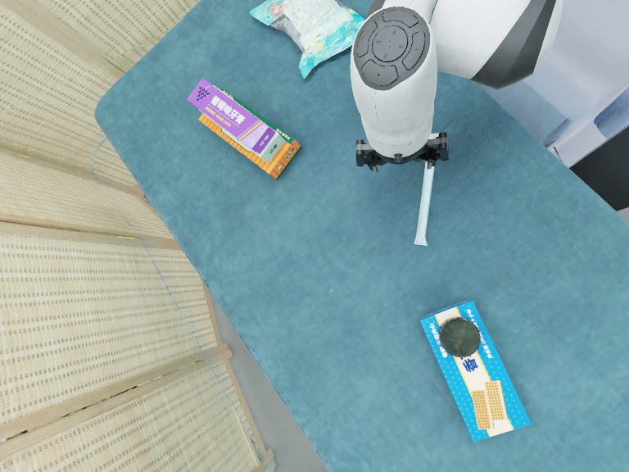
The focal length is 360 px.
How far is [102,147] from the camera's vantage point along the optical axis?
59.10 inches

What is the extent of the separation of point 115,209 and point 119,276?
39.6 centimetres

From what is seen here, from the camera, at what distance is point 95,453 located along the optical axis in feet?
2.84

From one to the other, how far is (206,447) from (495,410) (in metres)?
0.99

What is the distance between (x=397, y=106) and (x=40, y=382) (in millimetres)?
976

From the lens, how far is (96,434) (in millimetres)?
889

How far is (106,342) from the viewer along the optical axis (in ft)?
3.36

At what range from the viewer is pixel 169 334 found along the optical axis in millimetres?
1281

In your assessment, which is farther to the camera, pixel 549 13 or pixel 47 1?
pixel 47 1

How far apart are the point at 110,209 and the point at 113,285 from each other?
410 millimetres

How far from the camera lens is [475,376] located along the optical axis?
0.59 m

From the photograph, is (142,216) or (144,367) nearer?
(144,367)

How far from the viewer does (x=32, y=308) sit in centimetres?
86.6

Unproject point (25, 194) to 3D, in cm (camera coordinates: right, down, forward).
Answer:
(-86.8, -12.4, 107.0)

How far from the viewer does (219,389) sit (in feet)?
4.59

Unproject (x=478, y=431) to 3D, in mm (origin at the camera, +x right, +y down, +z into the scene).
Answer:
(268, 318, 580)

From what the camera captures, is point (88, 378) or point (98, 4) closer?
point (88, 378)
